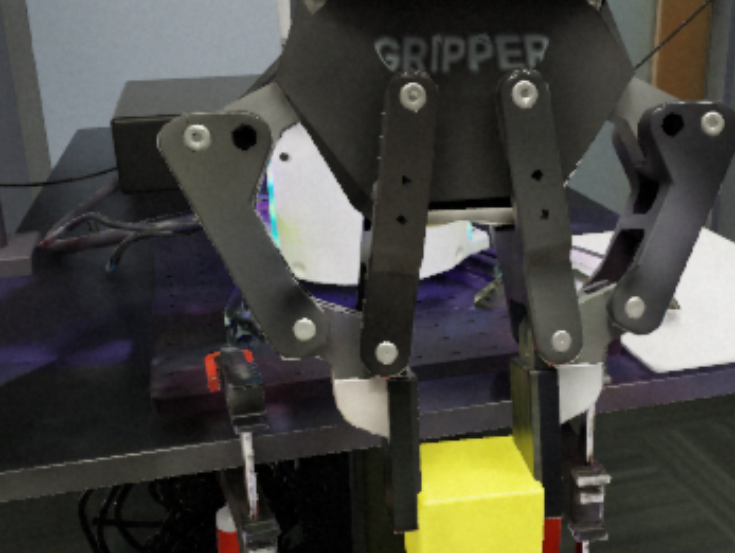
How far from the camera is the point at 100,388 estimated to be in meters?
0.601

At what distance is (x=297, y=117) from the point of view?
216 millimetres

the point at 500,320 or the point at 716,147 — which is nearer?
the point at 716,147

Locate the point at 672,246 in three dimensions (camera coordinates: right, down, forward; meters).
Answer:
(0.072, -0.007, 0.215)

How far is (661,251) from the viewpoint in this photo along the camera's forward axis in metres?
0.215

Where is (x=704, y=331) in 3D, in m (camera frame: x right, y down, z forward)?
(0.231, 0.038, 0.618)

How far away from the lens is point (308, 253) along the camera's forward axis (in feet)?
2.165

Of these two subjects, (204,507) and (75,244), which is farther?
(75,244)

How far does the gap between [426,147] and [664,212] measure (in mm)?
59

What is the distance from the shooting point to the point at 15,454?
0.523 metres

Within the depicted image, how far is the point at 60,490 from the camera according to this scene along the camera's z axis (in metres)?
0.514

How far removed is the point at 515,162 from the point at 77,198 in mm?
986

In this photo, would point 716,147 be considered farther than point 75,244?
No

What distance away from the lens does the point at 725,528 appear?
1.851 m

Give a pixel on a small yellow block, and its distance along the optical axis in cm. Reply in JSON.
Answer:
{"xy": [467, 482], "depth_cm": 22.0}

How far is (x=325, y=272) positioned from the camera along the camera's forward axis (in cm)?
65.4

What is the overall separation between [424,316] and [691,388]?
19.2 centimetres

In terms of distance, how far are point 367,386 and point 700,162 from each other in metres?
0.095
